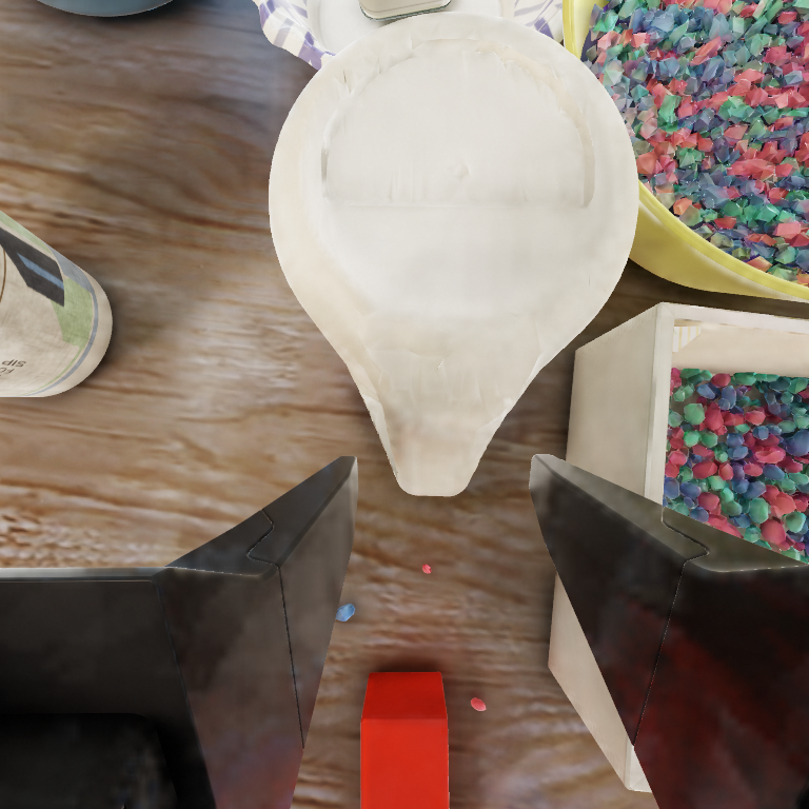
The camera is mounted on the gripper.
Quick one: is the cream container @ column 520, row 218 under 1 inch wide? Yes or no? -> No.
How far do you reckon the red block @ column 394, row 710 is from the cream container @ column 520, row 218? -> 6 inches.
